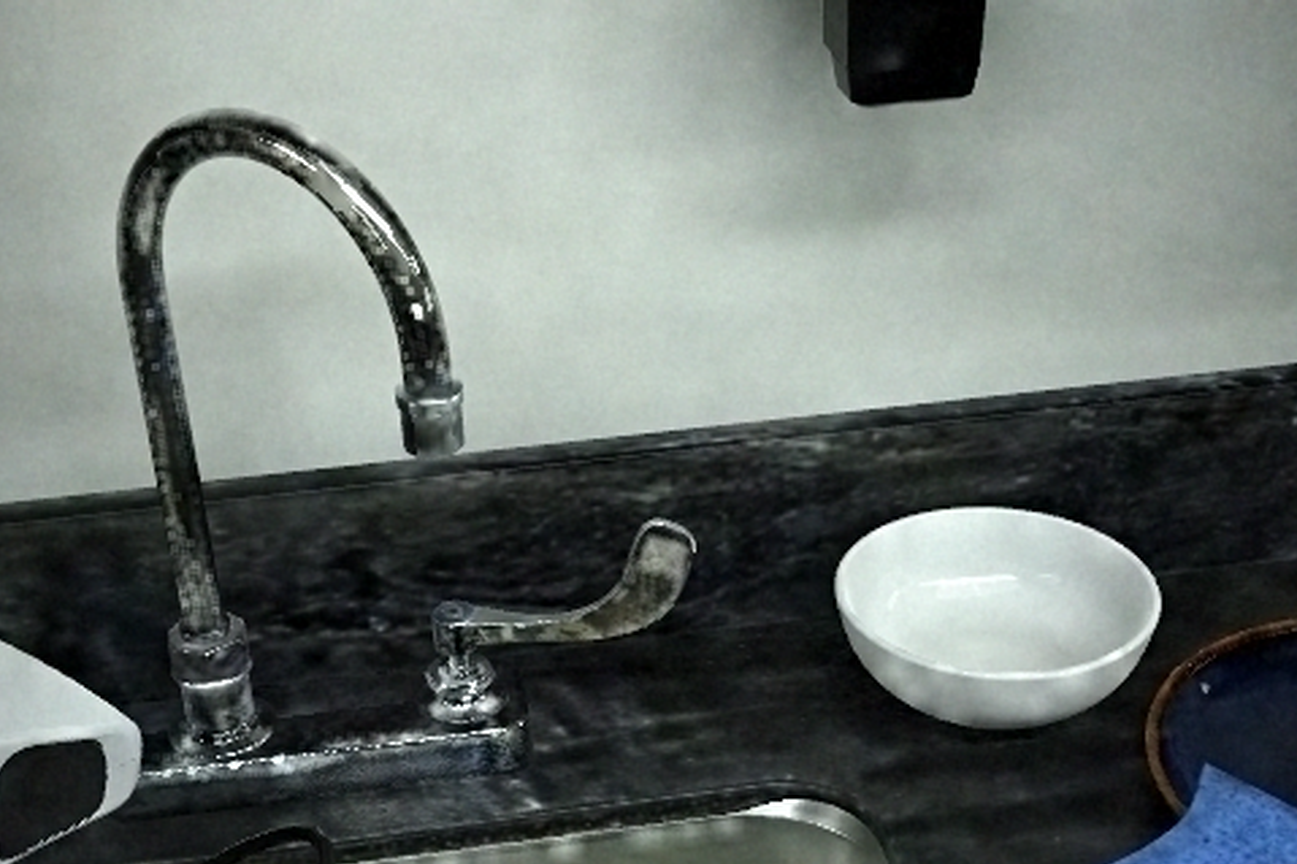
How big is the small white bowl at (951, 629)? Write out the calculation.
Actual size ≈ 13.1 cm
Edges: (842, 617), (1158, 617)
Apparent size = 1158 - 842 = 316 px
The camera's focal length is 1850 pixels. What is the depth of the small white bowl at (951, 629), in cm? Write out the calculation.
Distance = focal length · actual size / apparent size = 1850 · 13.1 / 316 = 76.7 cm
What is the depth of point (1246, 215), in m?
0.830
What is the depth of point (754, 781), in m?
0.772
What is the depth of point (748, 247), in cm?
79.7
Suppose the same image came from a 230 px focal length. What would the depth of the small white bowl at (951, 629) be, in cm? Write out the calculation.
Distance = focal length · actual size / apparent size = 230 · 13.1 / 316 = 9.5 cm
